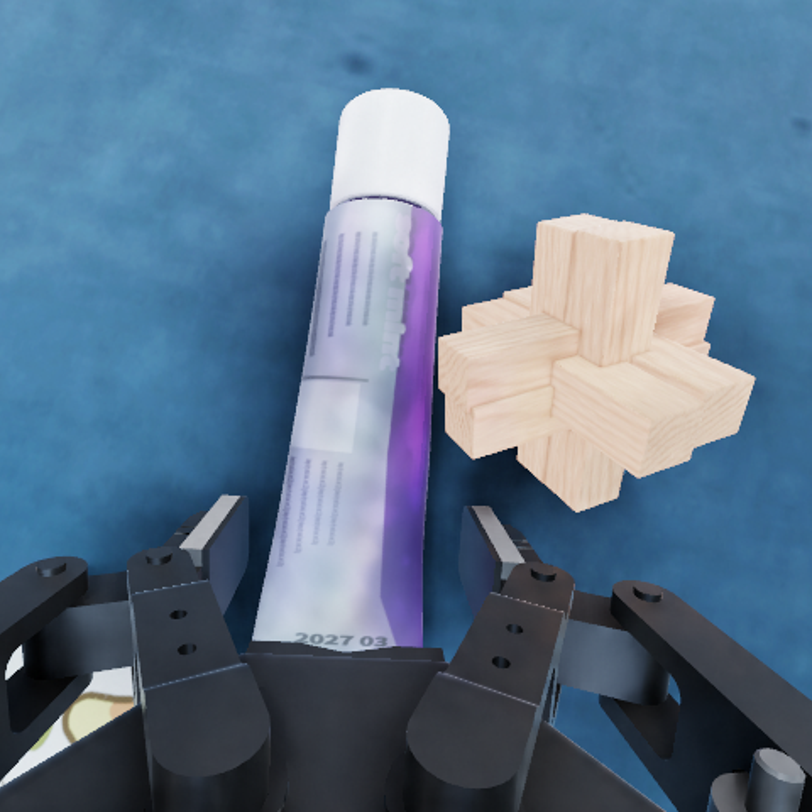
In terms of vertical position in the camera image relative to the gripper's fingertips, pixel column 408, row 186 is further up.
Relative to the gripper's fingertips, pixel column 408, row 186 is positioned 0.6 inches to the right, 3.8 inches up and 0.3 inches forward.
